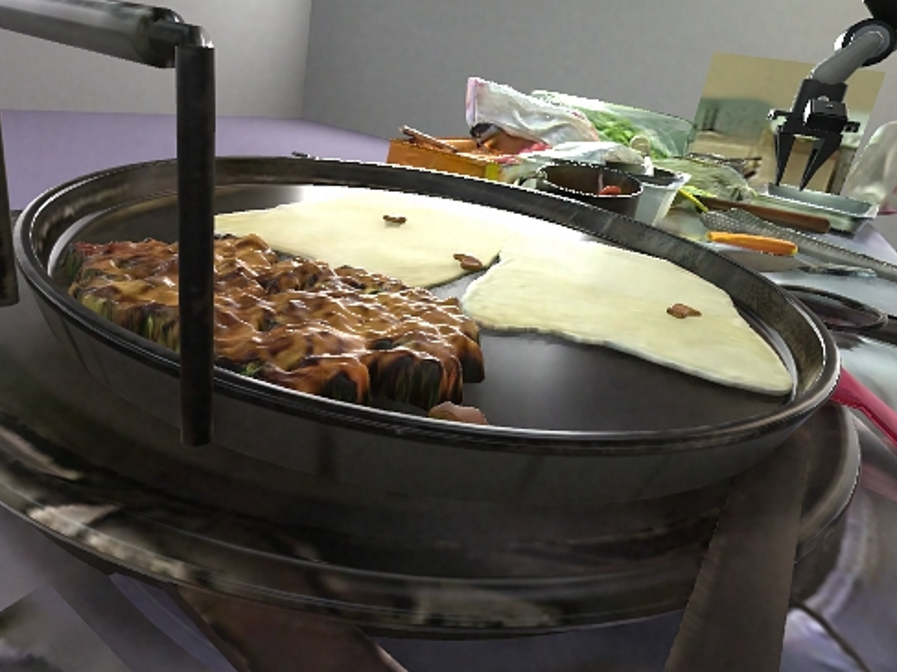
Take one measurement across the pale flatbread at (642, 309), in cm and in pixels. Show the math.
Actual size ≈ 20.9 cm
Endpoints: (486, 273), (760, 337)
Size in pixels = √((760 − 486)² + (337 − 273)²) = 281 px
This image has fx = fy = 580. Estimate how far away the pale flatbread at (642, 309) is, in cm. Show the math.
Distance = focal length × actual size / size in pixels = 580 × 20.9 / 281 = 43.1 cm
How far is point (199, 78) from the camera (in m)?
0.170
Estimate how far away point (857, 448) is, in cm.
33.7
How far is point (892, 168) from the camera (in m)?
1.448
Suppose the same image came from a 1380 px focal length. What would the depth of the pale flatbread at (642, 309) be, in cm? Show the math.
Distance = focal length × actual size / size in pixels = 1380 × 20.9 / 281 = 102.6 cm
